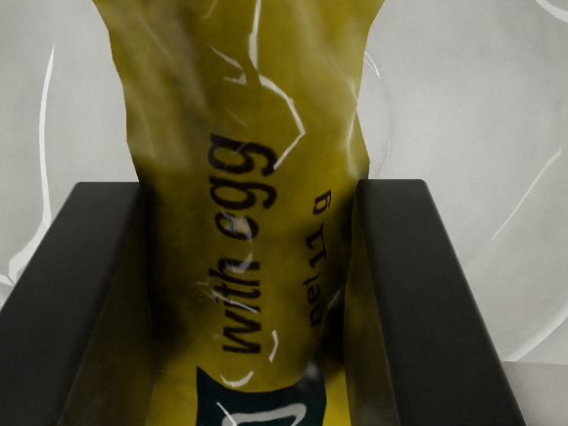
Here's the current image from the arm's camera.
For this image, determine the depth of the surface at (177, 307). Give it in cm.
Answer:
About 6.9cm
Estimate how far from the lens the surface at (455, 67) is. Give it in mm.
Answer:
About 125mm
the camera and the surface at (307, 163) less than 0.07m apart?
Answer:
Yes
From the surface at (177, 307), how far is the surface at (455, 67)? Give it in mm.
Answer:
About 77mm
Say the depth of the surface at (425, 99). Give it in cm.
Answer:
About 12.8cm
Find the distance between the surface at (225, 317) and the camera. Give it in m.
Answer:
About 0.067m
